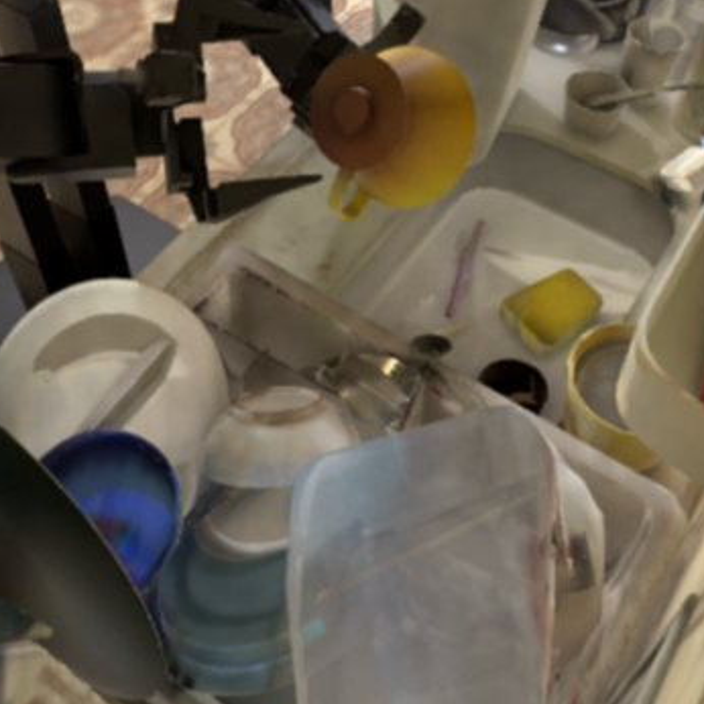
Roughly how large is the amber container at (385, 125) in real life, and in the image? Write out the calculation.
True size ≈ 12.3 cm
Edges: (315, 144), (476, 111)
Size in the image = √((476 - 315)² + (144 - 111)²) = 164 px
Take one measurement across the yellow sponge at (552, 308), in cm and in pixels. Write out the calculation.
True size ≈ 7.5 cm
Edges: (533, 285), (574, 333)
Size in the image = √((574 - 533)² + (333 - 285)²) = 63 px
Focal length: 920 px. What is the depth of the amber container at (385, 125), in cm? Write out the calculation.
Distance = focal length · true size / size in the image = 920 · 12.3 / 164 = 69.0 cm
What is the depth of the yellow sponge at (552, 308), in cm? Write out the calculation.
Distance = focal length · true size / size in the image = 920 · 7.5 / 63 = 109.5 cm
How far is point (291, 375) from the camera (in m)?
0.772
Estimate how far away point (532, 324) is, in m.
1.048
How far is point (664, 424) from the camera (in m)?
0.442
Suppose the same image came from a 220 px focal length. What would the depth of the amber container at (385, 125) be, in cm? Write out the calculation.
Distance = focal length · true size / size in the image = 220 · 12.3 / 164 = 16.5 cm
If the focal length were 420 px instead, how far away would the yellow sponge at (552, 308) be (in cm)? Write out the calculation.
Distance = focal length · true size / size in the image = 420 · 7.5 / 63 = 50.0 cm
